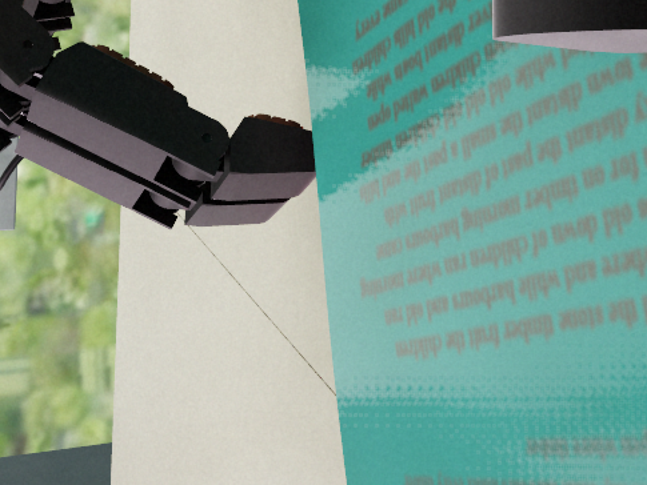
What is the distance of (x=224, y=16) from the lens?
0.527 m

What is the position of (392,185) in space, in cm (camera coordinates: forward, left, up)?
(23.7, -1.4, 1.1)

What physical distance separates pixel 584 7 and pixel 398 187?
0.191 m

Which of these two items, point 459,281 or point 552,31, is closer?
point 552,31

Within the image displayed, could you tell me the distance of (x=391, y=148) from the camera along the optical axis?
0.237 meters

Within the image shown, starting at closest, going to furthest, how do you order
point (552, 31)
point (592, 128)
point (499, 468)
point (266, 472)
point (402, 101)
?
point (552, 31) < point (592, 128) < point (499, 468) < point (402, 101) < point (266, 472)

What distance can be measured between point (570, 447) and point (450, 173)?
0.057 metres

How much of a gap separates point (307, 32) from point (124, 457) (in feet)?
1.704

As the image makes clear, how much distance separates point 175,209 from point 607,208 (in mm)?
179

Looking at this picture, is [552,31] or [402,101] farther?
[402,101]

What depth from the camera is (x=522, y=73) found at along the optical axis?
0.621 feet

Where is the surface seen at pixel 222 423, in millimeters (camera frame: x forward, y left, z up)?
(556, 46, -83)

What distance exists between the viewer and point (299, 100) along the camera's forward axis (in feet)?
1.465

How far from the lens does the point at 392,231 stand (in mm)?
238

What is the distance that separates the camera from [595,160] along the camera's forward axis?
172 mm

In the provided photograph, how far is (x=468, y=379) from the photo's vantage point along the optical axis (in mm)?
213

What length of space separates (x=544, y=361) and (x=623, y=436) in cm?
2.3

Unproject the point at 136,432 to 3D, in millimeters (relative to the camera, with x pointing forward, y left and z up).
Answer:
(716, 108, -111)

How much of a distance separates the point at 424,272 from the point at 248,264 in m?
0.289

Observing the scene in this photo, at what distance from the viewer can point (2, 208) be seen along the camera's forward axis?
1407 mm

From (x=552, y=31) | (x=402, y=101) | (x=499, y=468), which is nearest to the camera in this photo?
(x=552, y=31)

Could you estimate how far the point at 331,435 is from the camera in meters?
0.432
